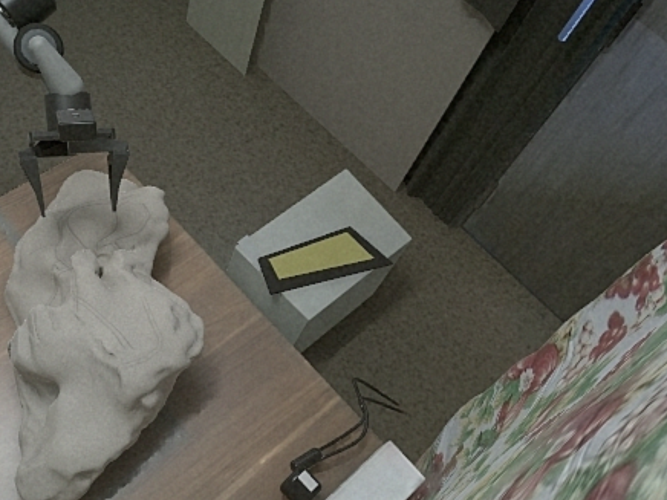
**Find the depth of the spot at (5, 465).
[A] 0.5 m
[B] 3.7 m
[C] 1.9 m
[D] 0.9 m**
[D]

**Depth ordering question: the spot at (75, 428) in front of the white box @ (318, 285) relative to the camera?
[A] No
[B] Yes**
[B]

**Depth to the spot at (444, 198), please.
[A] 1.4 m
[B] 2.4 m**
[B]

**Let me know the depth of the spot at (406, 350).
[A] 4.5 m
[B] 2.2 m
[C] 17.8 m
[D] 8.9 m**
[B]

